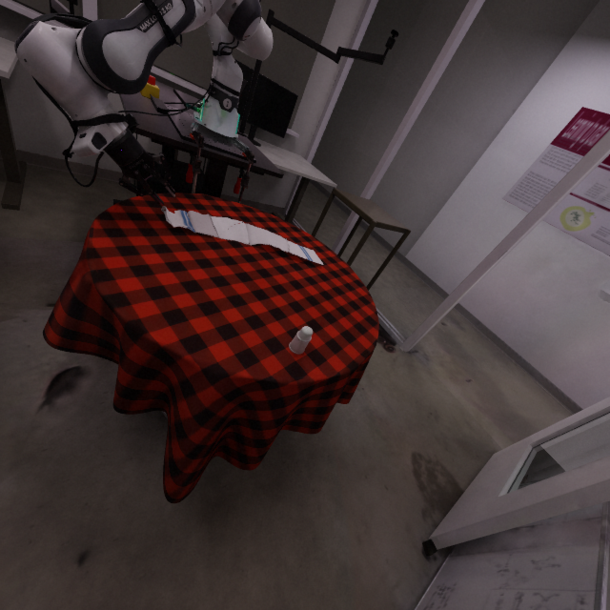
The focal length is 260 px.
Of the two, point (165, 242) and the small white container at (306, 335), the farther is point (165, 242).
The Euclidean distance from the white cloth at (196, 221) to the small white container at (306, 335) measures 57.0 cm.
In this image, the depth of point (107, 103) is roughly 55.2 cm.
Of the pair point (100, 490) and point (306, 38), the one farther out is point (306, 38).
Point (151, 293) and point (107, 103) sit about 40.8 cm from each other.
